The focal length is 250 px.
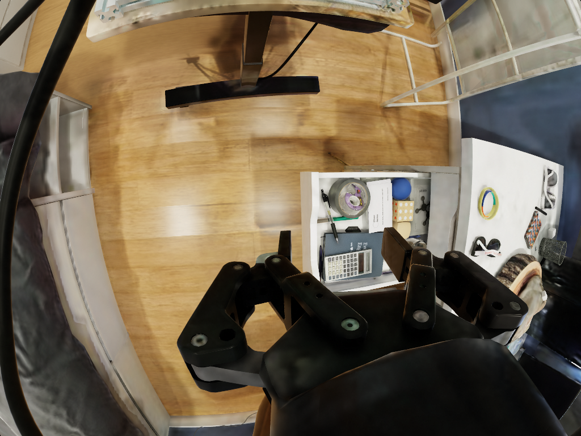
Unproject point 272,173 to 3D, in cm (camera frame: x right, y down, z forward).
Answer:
(-7.9, -19.7, 109.1)

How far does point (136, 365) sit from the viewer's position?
104.3 cm

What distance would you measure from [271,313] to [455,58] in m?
1.714

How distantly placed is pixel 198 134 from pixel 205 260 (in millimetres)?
569

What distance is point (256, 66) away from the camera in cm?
63.7

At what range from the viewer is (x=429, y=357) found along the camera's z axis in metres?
0.037

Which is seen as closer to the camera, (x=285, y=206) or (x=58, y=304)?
(x=58, y=304)

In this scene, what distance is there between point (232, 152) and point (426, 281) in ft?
3.425

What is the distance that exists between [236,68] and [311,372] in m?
1.177

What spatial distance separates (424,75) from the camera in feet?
3.779

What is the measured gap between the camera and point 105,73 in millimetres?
824

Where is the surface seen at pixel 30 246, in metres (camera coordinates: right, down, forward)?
(-0.761, 0.084, 0.442)

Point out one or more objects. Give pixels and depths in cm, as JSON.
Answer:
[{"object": "grey calculator", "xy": [356, 264], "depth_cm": 64.4}, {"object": "dark blue book", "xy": [366, 238], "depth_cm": 65.0}, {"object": "wire pen cup", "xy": [542, 242], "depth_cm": 57.2}, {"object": "white sunglasses", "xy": [550, 178], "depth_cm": 50.1}]

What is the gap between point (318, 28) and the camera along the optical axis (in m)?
0.993

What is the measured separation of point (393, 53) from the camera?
109.1 centimetres

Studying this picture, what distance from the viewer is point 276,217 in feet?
3.714

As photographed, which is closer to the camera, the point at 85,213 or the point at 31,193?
the point at 31,193

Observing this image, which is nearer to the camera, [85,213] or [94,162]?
[85,213]
